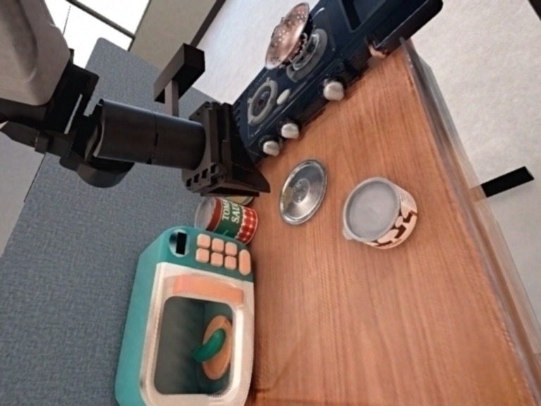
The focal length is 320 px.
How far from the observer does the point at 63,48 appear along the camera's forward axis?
25.5 centimetres

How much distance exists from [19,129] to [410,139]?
0.366 metres

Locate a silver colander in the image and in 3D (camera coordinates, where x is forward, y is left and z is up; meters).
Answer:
(293, 53), at (0.424, -0.031, 0.200)

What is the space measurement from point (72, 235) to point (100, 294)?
0.300ft

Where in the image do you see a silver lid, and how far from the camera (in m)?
(307, 178), 0.450 m

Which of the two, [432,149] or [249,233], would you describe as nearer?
[432,149]

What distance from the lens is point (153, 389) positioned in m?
0.331

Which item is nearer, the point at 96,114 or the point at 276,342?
the point at 96,114

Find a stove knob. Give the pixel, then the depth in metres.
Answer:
(332, 89), 0.435 metres

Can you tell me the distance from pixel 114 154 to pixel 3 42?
0.394 ft

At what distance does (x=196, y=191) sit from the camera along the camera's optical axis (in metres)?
0.381

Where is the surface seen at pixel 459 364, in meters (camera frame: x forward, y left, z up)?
(0.239, -0.143, -0.122)

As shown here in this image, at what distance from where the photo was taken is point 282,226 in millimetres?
469

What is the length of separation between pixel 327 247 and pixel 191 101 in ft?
1.629

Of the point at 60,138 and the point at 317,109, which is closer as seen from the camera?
the point at 60,138

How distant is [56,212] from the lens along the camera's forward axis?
1.456 feet

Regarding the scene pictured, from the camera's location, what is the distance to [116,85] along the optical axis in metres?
0.600

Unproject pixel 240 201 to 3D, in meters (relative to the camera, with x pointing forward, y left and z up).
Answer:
(0.562, 0.053, 0.002)

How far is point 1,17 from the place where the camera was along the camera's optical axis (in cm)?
18.9

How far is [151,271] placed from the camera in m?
0.411
